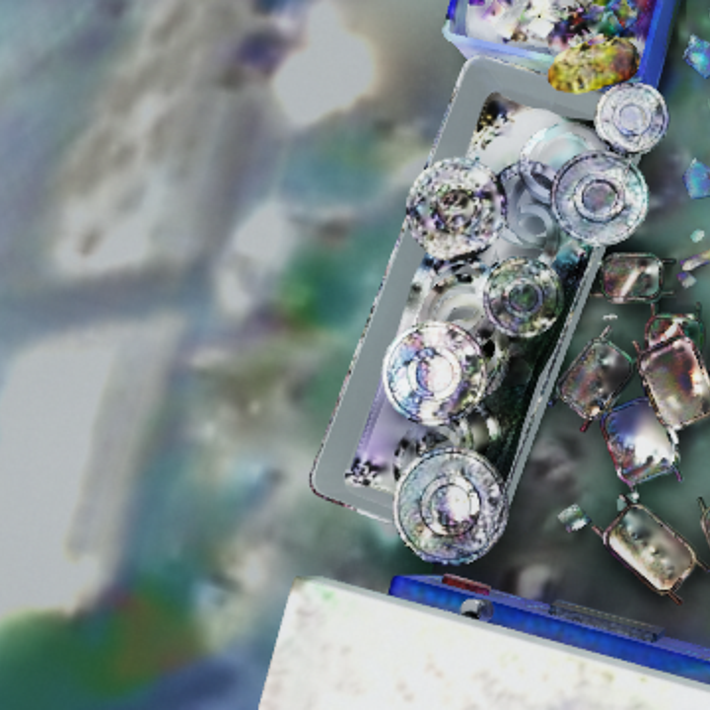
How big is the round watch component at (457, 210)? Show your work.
Physical size ≈ 5.0 cm
Opposite edges: (457, 157), (457, 259)
Size in the image = 259 − 157 = 102 px
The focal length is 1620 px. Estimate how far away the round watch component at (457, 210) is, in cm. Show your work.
Distance from the camera = focal length × physical size ÷ size in the image = 1620 × 5.0 ÷ 102 = 79.4 cm
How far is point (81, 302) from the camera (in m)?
0.861
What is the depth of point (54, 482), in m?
0.851
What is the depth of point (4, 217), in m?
0.877
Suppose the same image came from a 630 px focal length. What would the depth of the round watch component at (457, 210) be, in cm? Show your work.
Distance from the camera = focal length × physical size ÷ size in the image = 630 × 5.0 ÷ 102 = 30.9 cm
